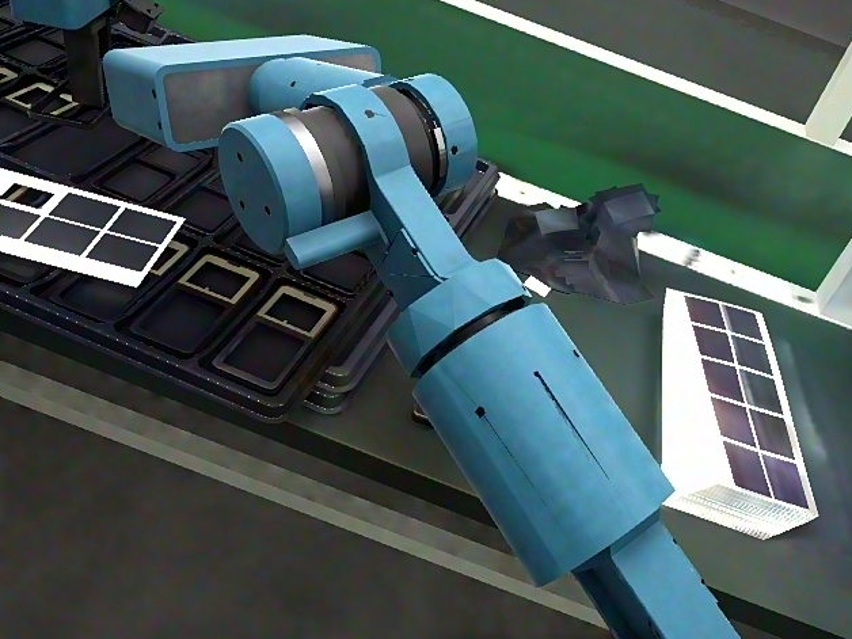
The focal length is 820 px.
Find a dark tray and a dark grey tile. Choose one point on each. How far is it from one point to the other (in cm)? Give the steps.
Dark tray: pixel (200, 365), depth ≈ 56.5 cm
Dark grey tile: pixel (52, 231), depth ≈ 60.9 cm
Difference in the image plane ≈ 15.9 cm
Depth difference = 60.9 - 56.5 = 4.4 cm
Straight-line distance = sqrt(difference in the image plane^2 + depth difference^2) = sqrt(15.9^2 + 4.4^2) = 16.5 cm
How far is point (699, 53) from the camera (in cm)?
139.5
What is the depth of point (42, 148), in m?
0.694
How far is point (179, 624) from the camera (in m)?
1.332
